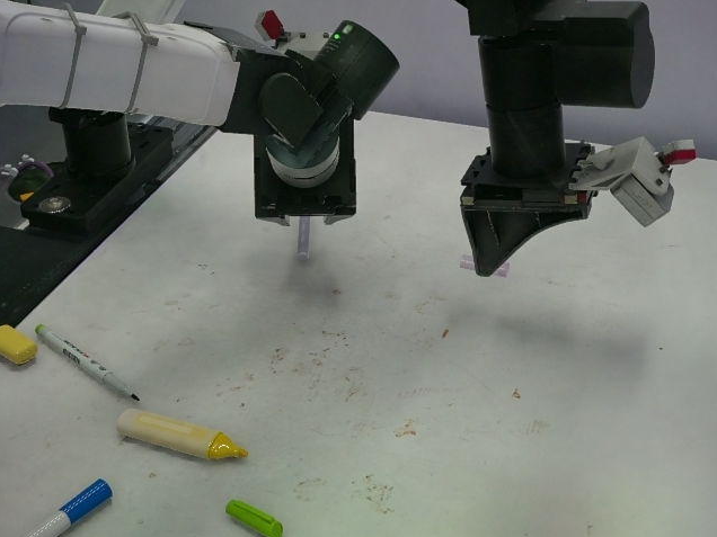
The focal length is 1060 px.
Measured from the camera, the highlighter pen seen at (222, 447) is 29.9 inches away.
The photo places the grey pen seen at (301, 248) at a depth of 38.8 inches.
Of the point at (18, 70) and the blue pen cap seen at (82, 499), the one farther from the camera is the blue pen cap seen at (82, 499).
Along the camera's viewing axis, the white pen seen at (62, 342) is 34.1 inches out.
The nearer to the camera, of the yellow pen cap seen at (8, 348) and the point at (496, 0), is the point at (496, 0).
